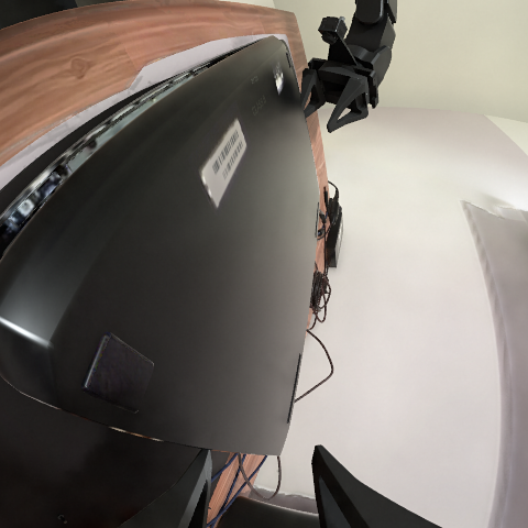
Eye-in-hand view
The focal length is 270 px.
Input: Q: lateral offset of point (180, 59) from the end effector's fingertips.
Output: Left: 5 centimeters.
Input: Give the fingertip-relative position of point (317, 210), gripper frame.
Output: Right: 9 centimeters / up: 10 centimeters / forward: 30 centimeters.
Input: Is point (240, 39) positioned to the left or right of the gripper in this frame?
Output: Left.
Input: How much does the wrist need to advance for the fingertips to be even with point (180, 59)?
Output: 9 centimeters.
